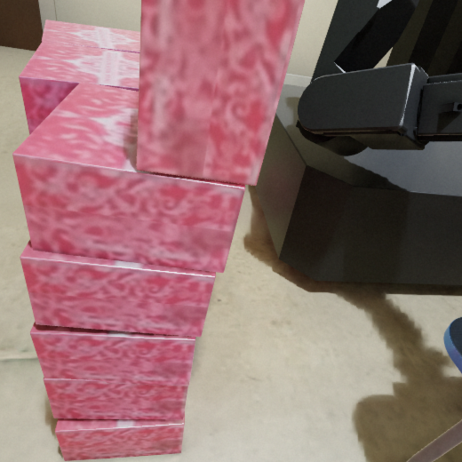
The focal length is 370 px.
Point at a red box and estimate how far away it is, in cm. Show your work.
Position in the image: (145, 402)
Edge pixels: (48, 397), (185, 405)
Size in pixels = √((185 - 48)² + (405 - 397)²) = 137 px
Actual size ≈ 14.0 cm
Distance = focal length × actual size / size in pixels = 370 × 14.0 / 137 = 37.8 cm
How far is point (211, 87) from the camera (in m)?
0.203
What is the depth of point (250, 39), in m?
0.190
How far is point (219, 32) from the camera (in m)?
0.186
